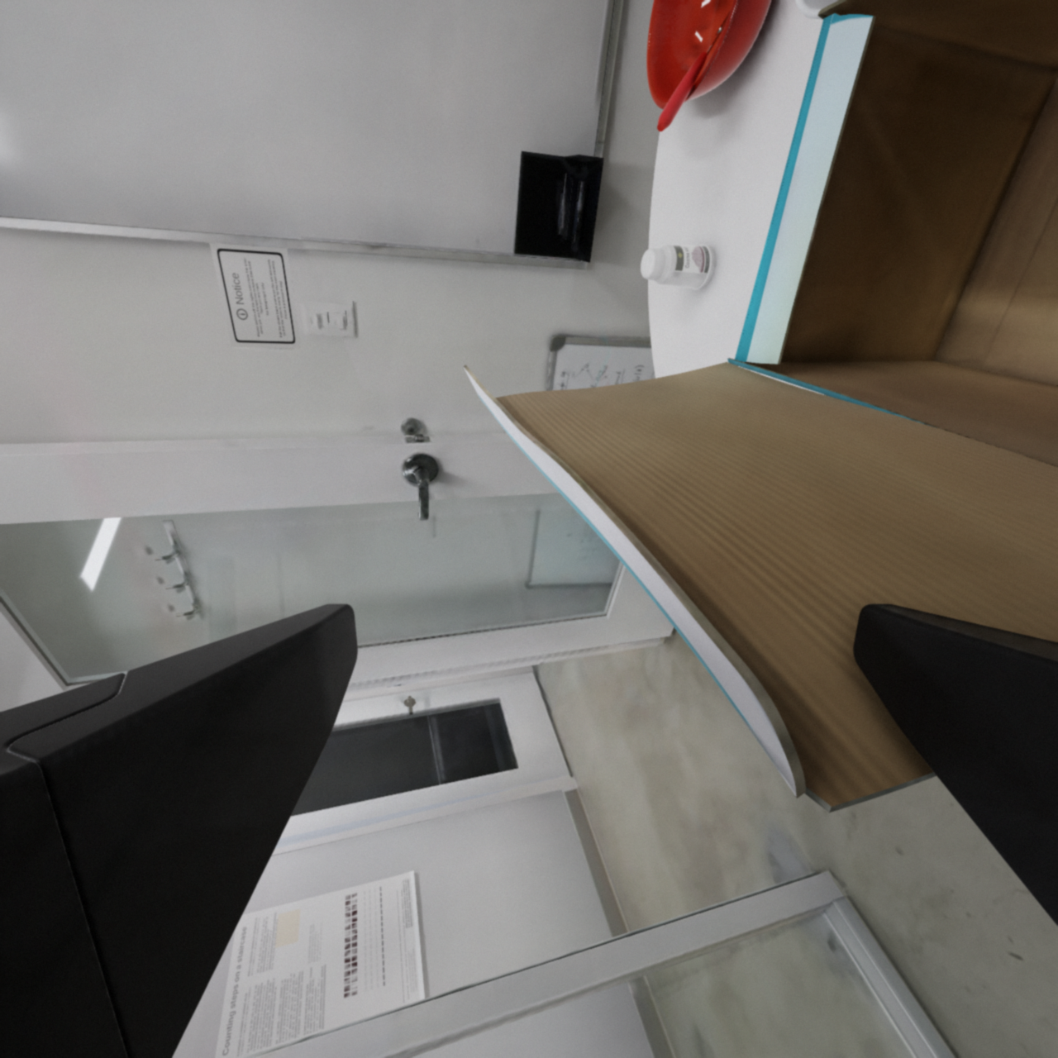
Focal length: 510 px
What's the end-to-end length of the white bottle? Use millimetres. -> 79
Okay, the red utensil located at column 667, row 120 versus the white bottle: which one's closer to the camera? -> red utensil
